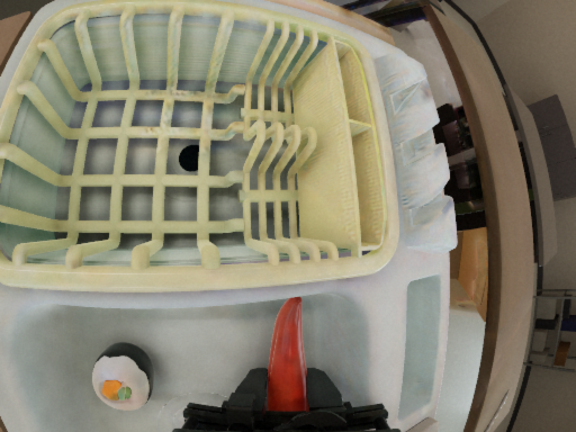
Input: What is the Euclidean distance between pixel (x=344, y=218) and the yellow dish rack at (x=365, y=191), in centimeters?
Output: around 2.1cm
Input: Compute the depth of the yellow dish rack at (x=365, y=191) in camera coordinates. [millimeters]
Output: around 117mm
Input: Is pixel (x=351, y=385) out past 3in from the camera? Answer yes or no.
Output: yes
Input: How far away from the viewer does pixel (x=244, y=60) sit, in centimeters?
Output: around 13.3cm
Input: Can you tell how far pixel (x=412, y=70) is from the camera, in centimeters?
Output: around 11.8cm
